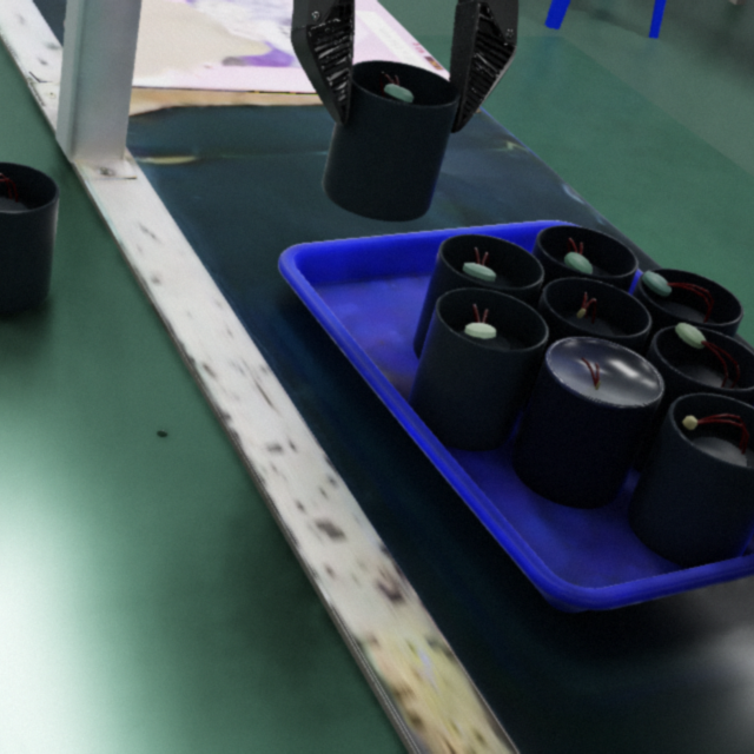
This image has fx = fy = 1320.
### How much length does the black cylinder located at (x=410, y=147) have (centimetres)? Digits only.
9.2

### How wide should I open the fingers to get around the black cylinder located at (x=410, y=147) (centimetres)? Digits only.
6.1

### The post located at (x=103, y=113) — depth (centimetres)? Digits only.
92.8

